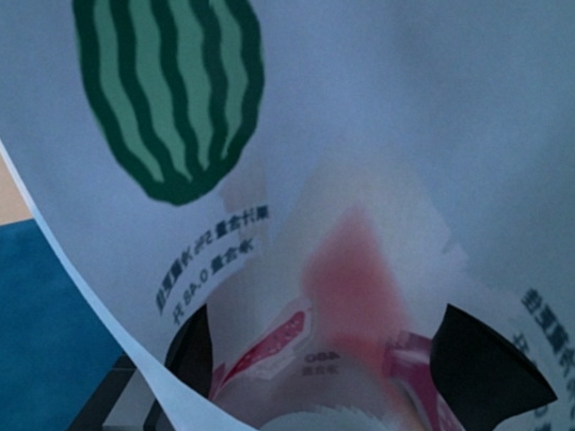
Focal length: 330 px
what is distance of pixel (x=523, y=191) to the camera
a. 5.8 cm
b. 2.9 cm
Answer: a
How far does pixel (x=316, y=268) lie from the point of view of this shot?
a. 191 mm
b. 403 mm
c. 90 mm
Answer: c
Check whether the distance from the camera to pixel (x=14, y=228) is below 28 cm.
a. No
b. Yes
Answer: b
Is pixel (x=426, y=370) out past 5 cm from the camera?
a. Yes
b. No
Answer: a
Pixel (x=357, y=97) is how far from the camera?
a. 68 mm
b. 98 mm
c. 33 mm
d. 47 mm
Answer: a
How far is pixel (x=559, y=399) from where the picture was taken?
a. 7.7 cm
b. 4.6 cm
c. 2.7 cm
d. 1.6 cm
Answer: b
